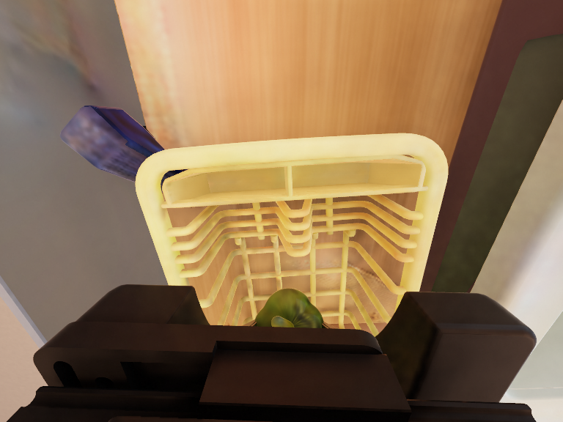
**Question:** What's the z-distance of the yellow dish rack near <427, 171> from the camera?
**Answer:** Around 8.6 cm.

**Question:** Judging from the image, how far is the yellow dish rack near <427, 171> from the spot at <114, 154>?
**Answer:** Around 13.7 cm.

**Question:** Give the depth of the spot at <395, 141> relative to the camera.
**Answer:** Around 7.9 cm.

**Question:** What's the 3D distance the spot at <229, 417> to the spot at <438, 397>?
**Answer:** Around 4.7 cm.

**Question:** What is the distance between the spot at <539, 167> and the spot at <395, 141>, measured point to point?
**Answer:** Around 4.3 cm.

**Question:** Estimate how far from the lens the spot at <438, 397> is.
**Answer:** Around 4.6 cm.

